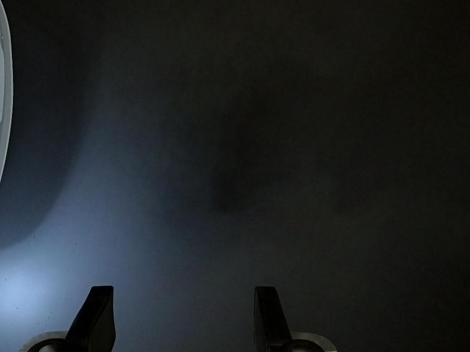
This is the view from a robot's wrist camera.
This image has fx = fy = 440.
distance from fingertips to point (443, 89)? Round it. Don't use digits.
Sixteen centimetres

Point (18, 12) closer than 7 centimetres to the fingertips?
No

Is point (319, 27) still farther away than 4 centimetres along the line the tool tip is pointing?
Yes

Tell me whether point (319, 27) is left or right of the end effector.
Right

